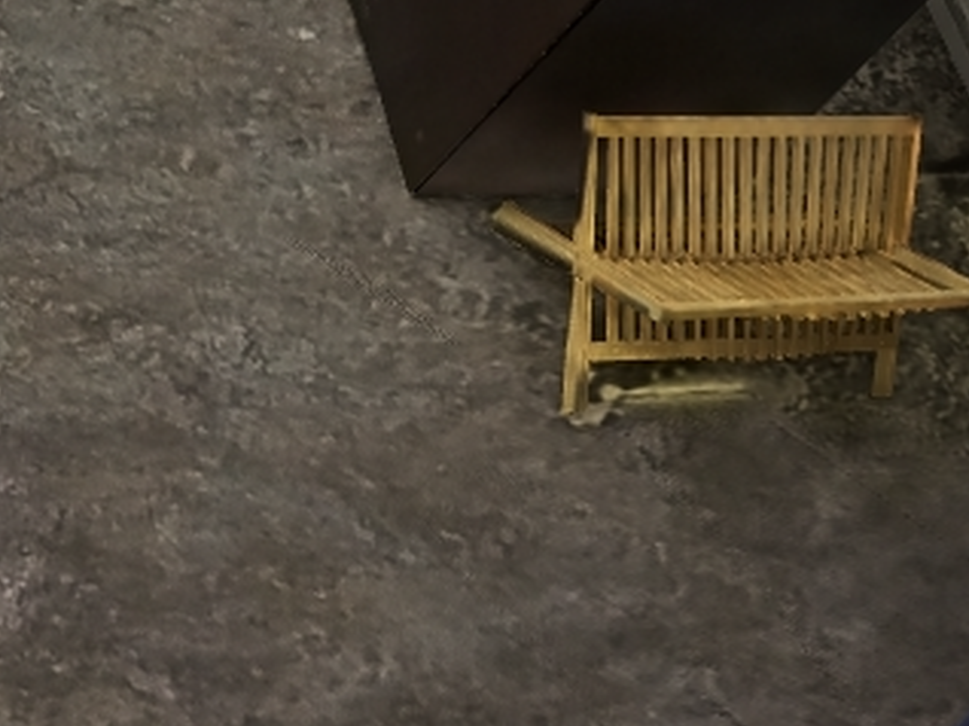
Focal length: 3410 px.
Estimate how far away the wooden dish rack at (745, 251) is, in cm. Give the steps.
Real size ≈ 28.3 cm
Edges: (735, 116), (749, 359)
Size in pixels = sqrt((749 - 735)^2 + (359 - 116)^2) = 243 px
Depth = focal length * real size / size in pixels = 3410 * 28.3 / 243 = 397.1 cm
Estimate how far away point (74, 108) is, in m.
3.792
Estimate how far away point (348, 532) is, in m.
3.644
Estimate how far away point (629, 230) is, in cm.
383.6
